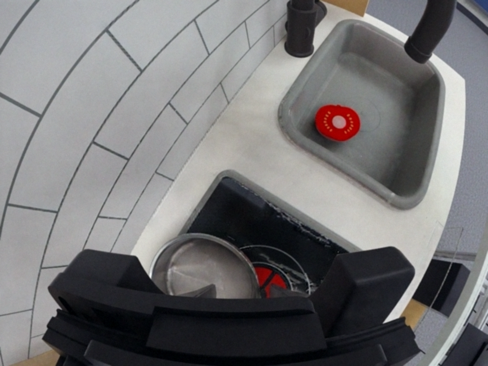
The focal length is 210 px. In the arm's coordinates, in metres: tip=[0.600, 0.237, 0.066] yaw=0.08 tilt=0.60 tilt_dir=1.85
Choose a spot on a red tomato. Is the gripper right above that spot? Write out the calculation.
Red tomato: at (326, 119)
Where the gripper would land: (247, 279)
Gap right in the image ≈ 0.095 m
Gap up in the image ≈ 0.169 m
Image right, in the arm's axes = (cos(yaw), sin(yaw)) = (cos(0.08), sin(0.08)) = (0.997, 0.080)
Image up, in the arm's axes = (-sin(yaw), cos(yaw)) = (-0.080, 0.997)
Move = gap right * image right + gap up * image up = 0.095 * (0.997, 0.080) + 0.169 * (-0.080, 0.997) = (0.081, 0.176) m
Target = tip + move = (0.600, 0.237) + (0.081, 0.176) = (0.681, 0.413) m
Length of the move = sqrt(0.081^2 + 0.176^2) = 0.194 m
Lined up (within 0.02 m)? 0.194 >= 0.02, so no
